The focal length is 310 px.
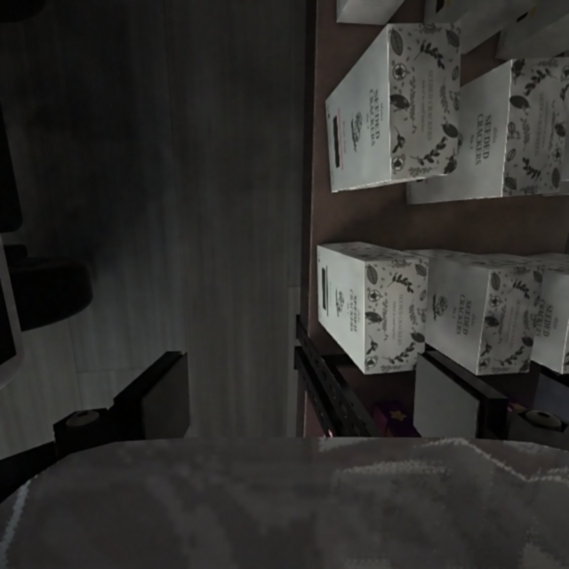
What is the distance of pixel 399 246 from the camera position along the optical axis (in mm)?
483

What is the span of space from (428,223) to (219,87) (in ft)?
1.251

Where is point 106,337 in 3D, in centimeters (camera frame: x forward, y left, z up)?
(52.5, 30.1, -8.9)

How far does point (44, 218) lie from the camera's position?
0.471 m

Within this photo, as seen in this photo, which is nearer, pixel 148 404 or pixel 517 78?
pixel 148 404

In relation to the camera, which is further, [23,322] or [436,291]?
[436,291]

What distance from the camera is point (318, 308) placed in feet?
1.573

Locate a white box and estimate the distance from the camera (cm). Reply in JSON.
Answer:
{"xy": [402, 117], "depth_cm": 26.9}

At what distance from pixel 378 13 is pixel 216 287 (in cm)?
44.1

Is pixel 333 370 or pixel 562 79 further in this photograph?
pixel 333 370

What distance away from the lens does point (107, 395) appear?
0.547m

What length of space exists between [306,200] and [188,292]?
251 millimetres

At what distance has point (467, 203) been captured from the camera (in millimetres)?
485

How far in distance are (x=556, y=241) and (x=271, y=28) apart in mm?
577

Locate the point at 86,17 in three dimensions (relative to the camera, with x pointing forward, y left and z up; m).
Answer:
(0.427, 0.272, 0.367)

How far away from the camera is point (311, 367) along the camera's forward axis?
1.662 feet

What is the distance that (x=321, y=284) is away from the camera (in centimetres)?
45.2

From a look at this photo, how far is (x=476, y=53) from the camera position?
0.438 metres
